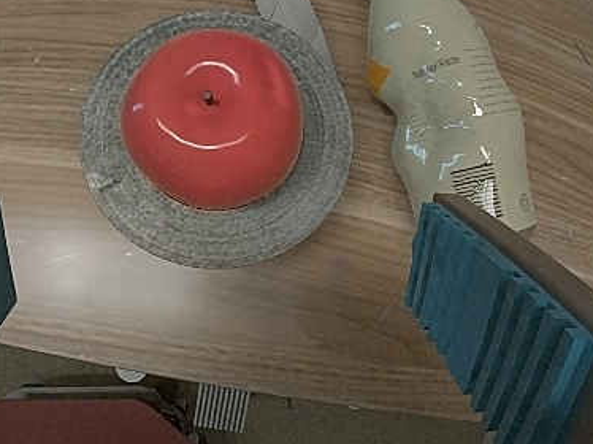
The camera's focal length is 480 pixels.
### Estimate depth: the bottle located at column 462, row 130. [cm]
About 22.4 centimeters.

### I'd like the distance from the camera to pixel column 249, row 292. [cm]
About 26.4 centimeters.

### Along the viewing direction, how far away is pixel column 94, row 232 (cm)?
About 25.2 centimeters.

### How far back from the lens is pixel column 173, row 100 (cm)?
About 16.8 centimeters.

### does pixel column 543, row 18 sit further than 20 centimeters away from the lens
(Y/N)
Y.

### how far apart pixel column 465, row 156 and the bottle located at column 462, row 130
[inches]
About 0.5 inches.

